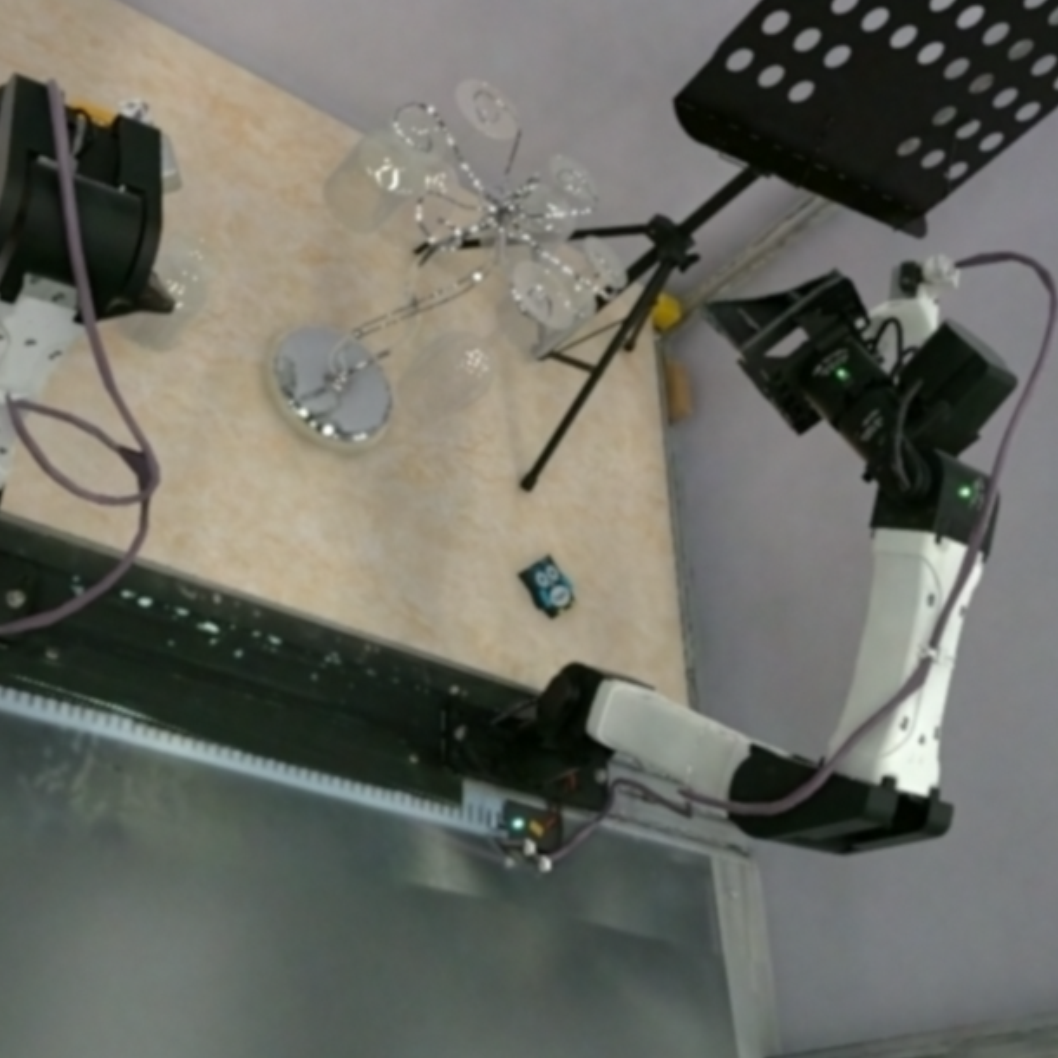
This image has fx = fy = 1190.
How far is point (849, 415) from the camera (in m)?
0.924
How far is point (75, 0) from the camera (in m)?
1.354
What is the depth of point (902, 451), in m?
0.853
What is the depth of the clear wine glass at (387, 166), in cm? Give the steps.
True span: about 12.8 cm
Edge pixels: (334, 220), (433, 121)
Span in pixels = sqrt((433 - 334)^2 + (220 - 121)^2) = 140 px
Depth = focal length * true span / span in pixels = 1190 * 12.8 / 140 = 108.8 cm
